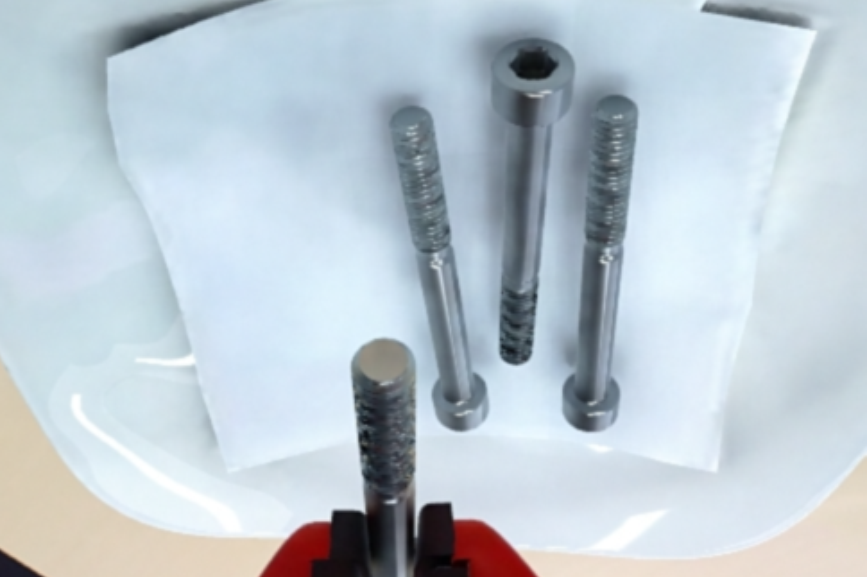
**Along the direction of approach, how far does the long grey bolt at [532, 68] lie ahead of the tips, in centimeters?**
2.4 centimeters

